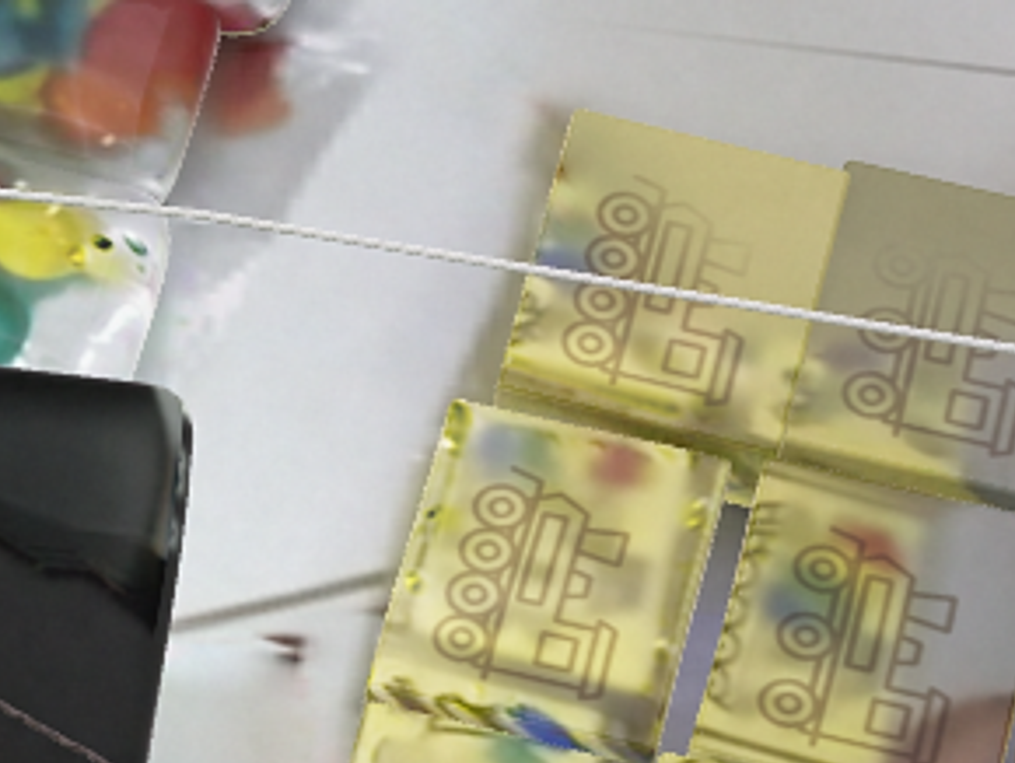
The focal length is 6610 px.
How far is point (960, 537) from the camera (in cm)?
290.8
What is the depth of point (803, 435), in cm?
292.9
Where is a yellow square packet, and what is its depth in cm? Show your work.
Pixel: (554, 516)
Opposite edges: (406, 547), (692, 618)
Size in pixels = √((692 - 406)² + (618 - 547)²) = 295 px
Physical size ≈ 12.9 cm
Depth = focal length · physical size / size in pixels = 6610 · 12.9 / 295 = 289.0 cm
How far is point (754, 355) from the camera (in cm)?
294.5
